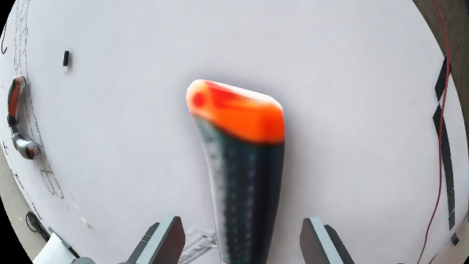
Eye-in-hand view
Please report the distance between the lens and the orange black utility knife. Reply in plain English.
The orange black utility knife has a depth from the camera of 82mm.
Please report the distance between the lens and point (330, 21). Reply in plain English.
Point (330, 21) has a depth from the camera of 90mm.
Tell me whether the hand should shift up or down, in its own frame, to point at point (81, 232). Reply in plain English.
In the gripper's own frame, the vertical direction toward point (81, 232) is down.
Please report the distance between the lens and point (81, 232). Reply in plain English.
Point (81, 232) has a depth from the camera of 138mm.
